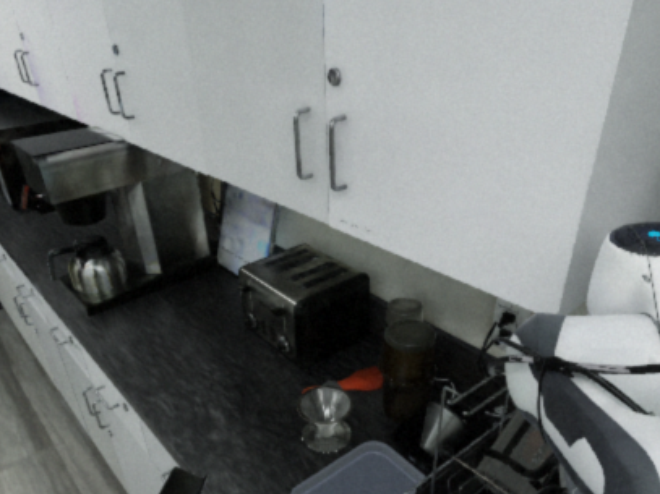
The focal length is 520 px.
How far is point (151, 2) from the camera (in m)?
1.04
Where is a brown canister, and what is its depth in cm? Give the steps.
Position in the image: (401, 352)
Edge pixels: (407, 319), (407, 387)
Size in pixels = 387 - 319 = 68 px
True size ≈ 13.5 cm
Distance = focal length × true size / size in pixels = 520 × 13.5 / 68 = 103.2 cm
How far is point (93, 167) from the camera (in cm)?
138.2
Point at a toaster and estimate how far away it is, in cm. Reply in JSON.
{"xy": [304, 316], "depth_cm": 118.9}
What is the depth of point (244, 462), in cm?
102.7
